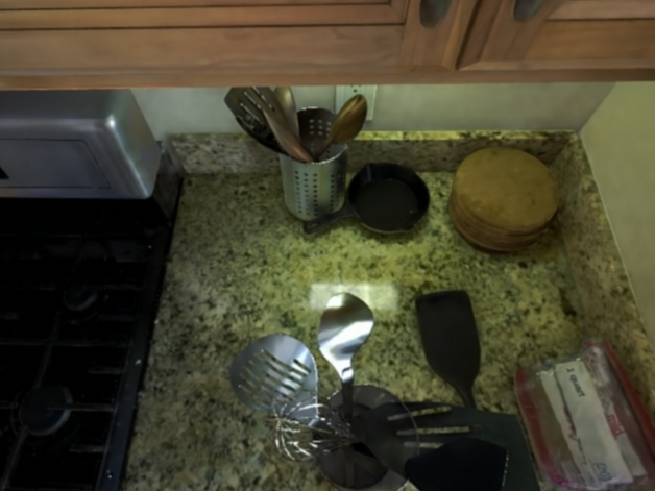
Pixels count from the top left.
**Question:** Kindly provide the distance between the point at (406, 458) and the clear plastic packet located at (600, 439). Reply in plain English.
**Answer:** Just about 295 millimeters.

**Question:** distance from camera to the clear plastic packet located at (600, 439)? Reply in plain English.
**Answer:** 569 millimeters from the camera.

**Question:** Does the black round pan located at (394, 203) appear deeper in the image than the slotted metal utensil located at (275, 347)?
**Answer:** Yes.

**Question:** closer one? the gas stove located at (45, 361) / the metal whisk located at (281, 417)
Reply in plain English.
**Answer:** Going with the metal whisk.

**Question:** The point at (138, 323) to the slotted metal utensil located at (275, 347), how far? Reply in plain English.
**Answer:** approx 374 millimeters

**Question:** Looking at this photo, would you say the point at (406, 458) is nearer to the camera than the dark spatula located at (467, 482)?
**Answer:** No.

